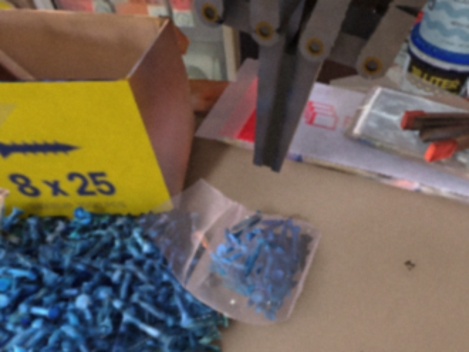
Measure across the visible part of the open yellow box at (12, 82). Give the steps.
Real size ≈ 13.1 cm
Opposite edges: (12, 9), (12, 207)
Size in the image = 207 - 9 = 198 px
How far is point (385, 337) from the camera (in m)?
0.192
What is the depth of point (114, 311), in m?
0.185
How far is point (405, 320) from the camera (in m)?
0.198
